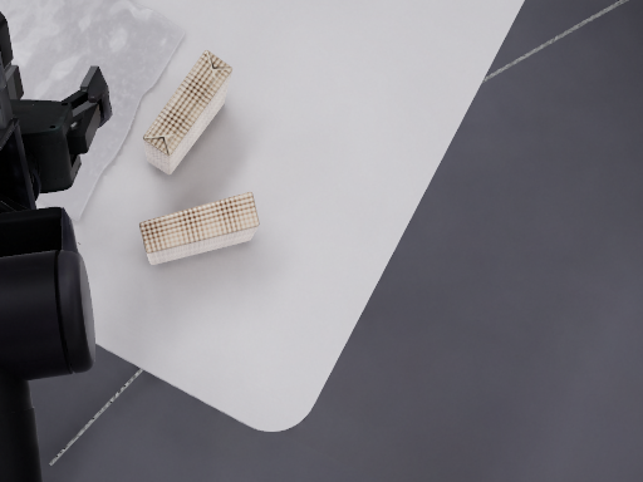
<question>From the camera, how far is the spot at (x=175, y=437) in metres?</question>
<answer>1.86 metres</answer>
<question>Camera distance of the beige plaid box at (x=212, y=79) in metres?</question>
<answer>1.02 metres</answer>
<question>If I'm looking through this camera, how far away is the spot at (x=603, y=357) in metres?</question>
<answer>1.96 metres</answer>
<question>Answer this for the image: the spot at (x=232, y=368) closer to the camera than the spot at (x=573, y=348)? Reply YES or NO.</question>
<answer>YES</answer>
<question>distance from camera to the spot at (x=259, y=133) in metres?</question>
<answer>1.13 metres</answer>
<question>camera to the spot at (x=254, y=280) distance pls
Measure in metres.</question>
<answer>1.11 metres</answer>
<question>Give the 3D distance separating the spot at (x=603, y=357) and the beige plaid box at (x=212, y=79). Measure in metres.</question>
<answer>1.16 metres</answer>
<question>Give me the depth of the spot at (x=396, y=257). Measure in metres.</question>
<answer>1.94 metres</answer>
